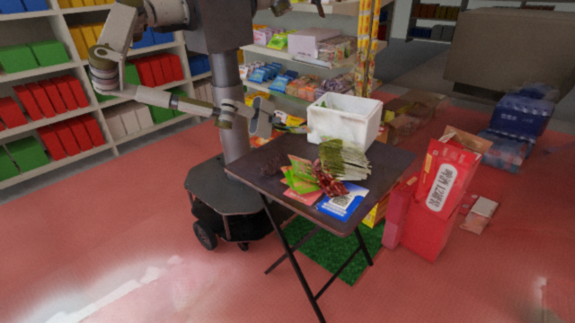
(1) What is the distance between the camera and the red carton at 396,209?
a. 5.2 feet b. 11.4 feet
Solution: a.
(2) For this image, is the blue card at 326,205 less than 6.7 feet away from the camera?
a. Yes b. No
Solution: a.
(3) Let me know the depth of the surface at 446,154.
a. 3.0 feet b. 4.3 feet
Solution: b.
(4) Figure out whether the red cardboard box at 461,156 or the surface at 391,298 is nearer the camera.
a. the surface at 391,298 b. the red cardboard box at 461,156
Solution: b.
(5) Tell me which of the white foam box at 343,120 and the surface at 334,268 sits nearer to the lens.
a. the white foam box at 343,120 b. the surface at 334,268
Solution: a.
(6) How much distance lies between the blue card at 326,205 and the surface at 136,184, point to point?
a. 6.3 feet b. 11.7 feet
Solution: a.
